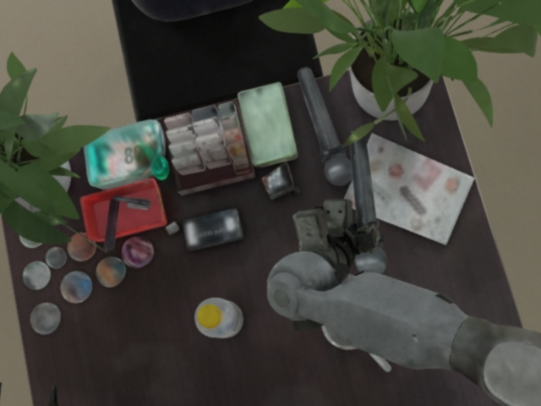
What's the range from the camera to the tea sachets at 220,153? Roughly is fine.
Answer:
5 ft
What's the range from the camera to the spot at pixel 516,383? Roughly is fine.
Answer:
3 ft
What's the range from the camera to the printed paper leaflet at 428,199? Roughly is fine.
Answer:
5 ft
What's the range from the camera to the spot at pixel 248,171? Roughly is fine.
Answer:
5 ft
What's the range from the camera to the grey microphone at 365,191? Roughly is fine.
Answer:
5 ft
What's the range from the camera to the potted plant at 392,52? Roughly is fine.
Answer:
5 ft
